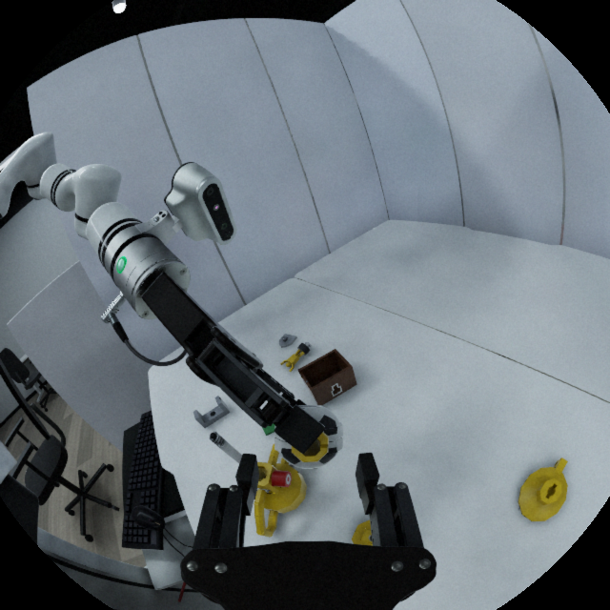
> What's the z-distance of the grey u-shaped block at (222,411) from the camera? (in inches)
17.2 in
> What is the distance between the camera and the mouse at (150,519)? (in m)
0.292 m
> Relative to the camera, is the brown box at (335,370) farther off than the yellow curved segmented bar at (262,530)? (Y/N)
Y
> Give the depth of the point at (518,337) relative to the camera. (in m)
0.351 m
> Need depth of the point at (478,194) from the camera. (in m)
0.686 m
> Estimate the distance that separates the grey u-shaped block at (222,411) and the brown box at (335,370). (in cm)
23.6 cm
